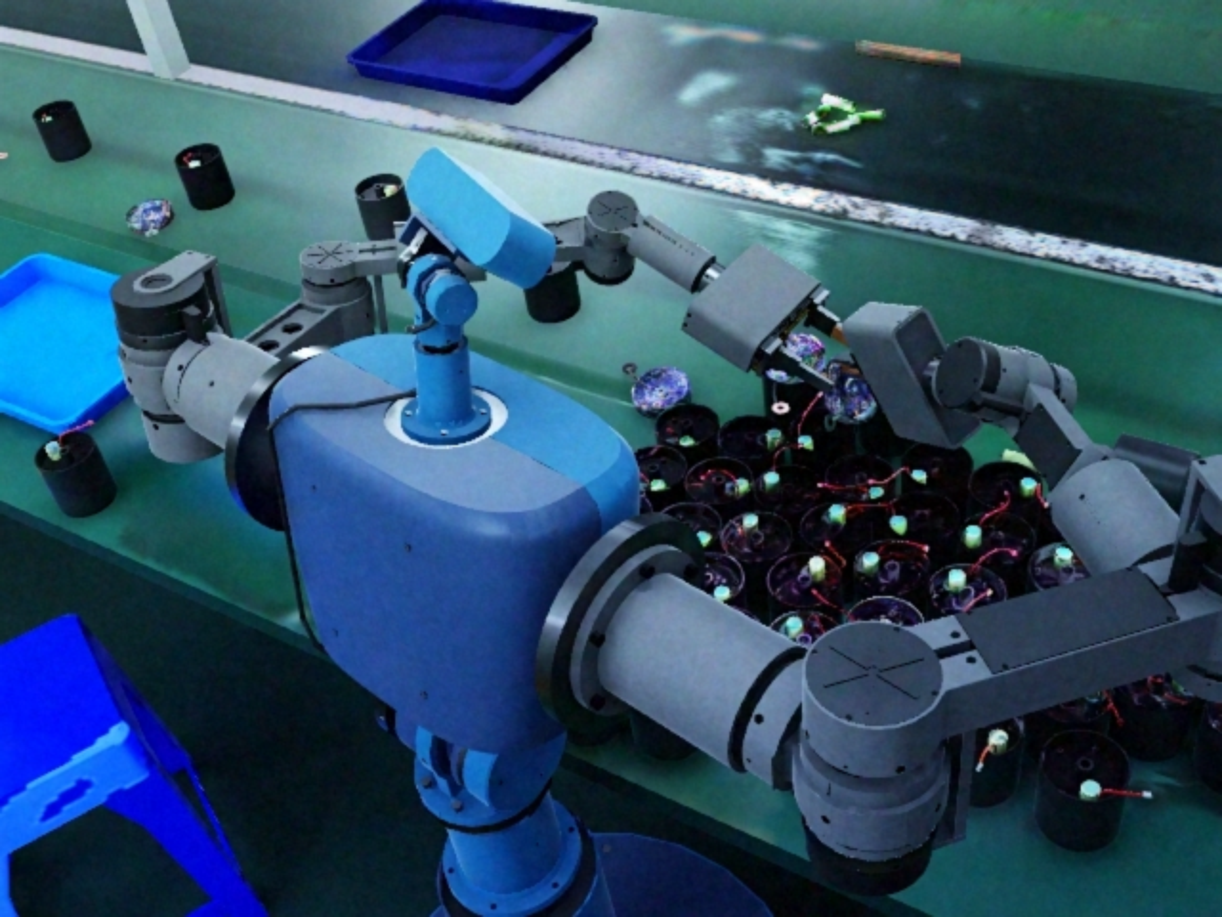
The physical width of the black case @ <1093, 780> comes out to 0.09 metres.
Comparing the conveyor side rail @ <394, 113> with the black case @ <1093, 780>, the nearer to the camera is the black case.
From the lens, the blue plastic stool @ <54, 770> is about 1.81 metres away.
